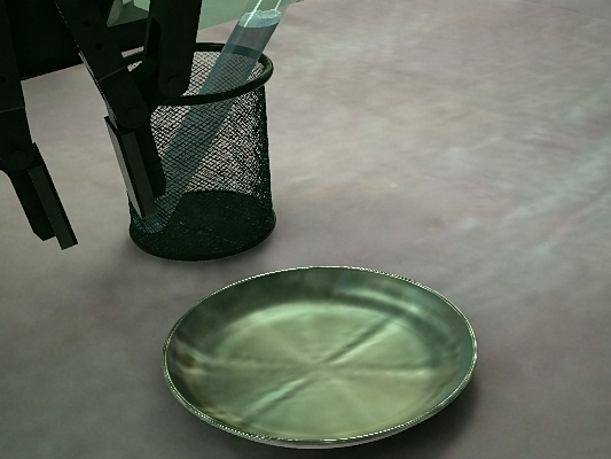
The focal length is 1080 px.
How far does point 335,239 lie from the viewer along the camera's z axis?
0.601m

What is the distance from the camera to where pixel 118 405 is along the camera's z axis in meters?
0.473

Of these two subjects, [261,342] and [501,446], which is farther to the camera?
[261,342]

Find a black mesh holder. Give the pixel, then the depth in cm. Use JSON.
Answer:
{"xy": [186, 236], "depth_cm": 57.9}

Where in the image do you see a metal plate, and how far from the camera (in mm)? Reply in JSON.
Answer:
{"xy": [288, 332], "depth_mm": 517}

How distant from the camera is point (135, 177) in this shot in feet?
1.338

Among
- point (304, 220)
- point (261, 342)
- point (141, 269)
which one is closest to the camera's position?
point (261, 342)

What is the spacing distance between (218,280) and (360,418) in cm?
14.1

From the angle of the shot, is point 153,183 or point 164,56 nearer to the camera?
point 164,56

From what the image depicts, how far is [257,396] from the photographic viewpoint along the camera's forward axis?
472 millimetres

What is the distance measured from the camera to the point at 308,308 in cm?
53.3

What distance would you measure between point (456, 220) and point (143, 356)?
20.5cm

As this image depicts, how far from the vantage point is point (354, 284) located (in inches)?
21.21

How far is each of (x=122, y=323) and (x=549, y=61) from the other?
1.506ft

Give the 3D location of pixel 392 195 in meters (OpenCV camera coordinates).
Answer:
(0.052, -0.020, 0.647)

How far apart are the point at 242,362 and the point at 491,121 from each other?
32.3cm

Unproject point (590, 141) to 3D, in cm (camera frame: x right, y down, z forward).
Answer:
(18.6, -5.7, 70.6)

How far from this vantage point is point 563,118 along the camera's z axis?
0.743 metres

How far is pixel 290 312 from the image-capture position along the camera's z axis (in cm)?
53.1
